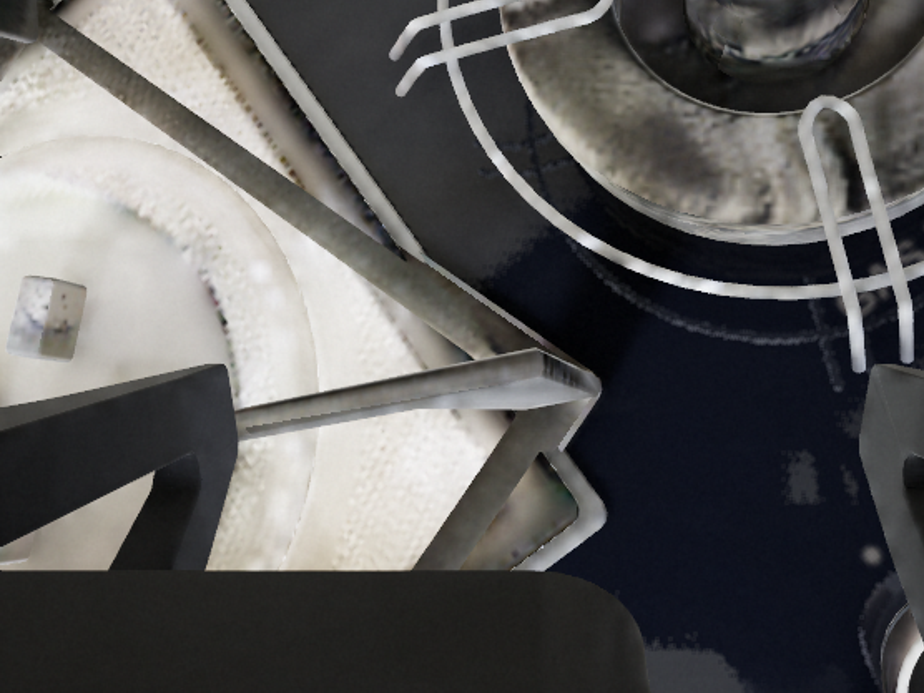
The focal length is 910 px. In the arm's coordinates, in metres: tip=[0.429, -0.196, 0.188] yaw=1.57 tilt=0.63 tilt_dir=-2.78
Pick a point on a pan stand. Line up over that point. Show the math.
Pan stand: at (539, 388)
Spot straight below the gripper: (638, 425)
Offset right in the picture ≈ -0.014 m
Offset up in the picture ≈ 0.006 m
Picture right, in the arm's axes = (cos(yaw), sin(yaw)) = (cos(1.57), sin(1.57)) = (0.001, 1.000)
Picture up, in the arm's axes = (-sin(yaw), cos(yaw)) = (-1.000, 0.001)
Move = offset right × picture right + offset up × picture up = -0.014 × (0.001, 1.000) + 0.006 × (-1.000, 0.001) = (-0.006, -0.014) m
New position = tip + move = (0.429, -0.196) + (-0.006, -0.014) = (0.423, -0.210) m
Length of the move = √((-0.006)² + (-0.014)²) = 0.015 m
Lined up before moving (within 0.02 m)? 0.015 < 0.02, so yes
